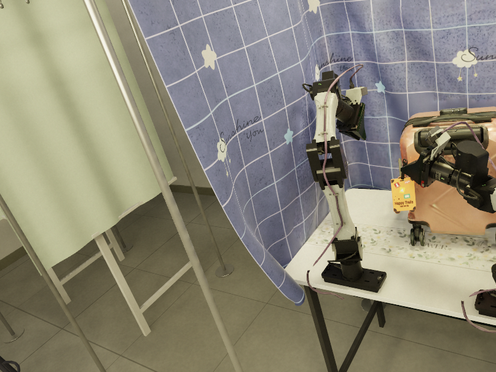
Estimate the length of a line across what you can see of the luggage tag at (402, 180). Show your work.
Real span ≈ 15.9 cm
Opposite edges: (400, 158), (405, 210)
Span in pixels = √((405 − 400)² + (210 − 158)²) = 52 px
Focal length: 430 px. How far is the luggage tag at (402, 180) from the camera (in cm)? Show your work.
Distance from the camera = focal length × real span / span in pixels = 430 × 15.9 / 52 = 131.5 cm
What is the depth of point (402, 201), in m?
1.27
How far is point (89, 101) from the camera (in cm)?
206.4
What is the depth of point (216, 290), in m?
2.69
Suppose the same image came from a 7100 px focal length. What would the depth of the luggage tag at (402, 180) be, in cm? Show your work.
Distance from the camera = focal length × real span / span in pixels = 7100 × 15.9 / 52 = 2171.0 cm
